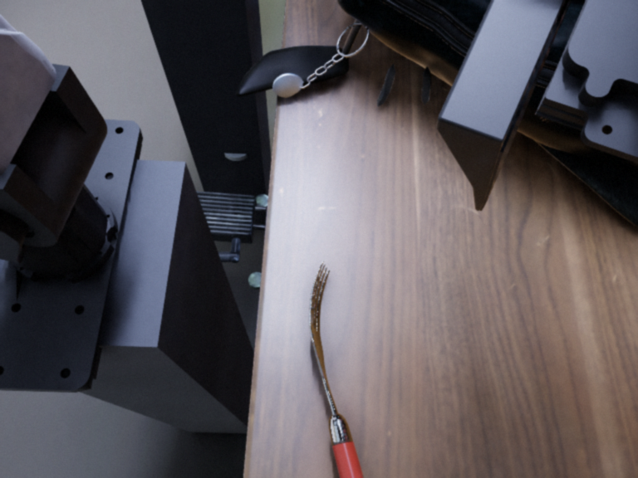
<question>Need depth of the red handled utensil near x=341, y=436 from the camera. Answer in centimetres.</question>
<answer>28.9 cm.</answer>
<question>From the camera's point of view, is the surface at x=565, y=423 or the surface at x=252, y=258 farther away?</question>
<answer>The surface at x=252, y=258.</answer>
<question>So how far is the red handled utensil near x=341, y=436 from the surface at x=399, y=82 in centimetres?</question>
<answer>28.1 cm.</answer>
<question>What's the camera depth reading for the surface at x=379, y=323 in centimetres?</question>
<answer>34.1 cm.</answer>
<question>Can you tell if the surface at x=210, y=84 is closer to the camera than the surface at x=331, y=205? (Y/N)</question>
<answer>N.</answer>
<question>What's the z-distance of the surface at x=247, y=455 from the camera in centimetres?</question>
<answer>30.5 cm.</answer>
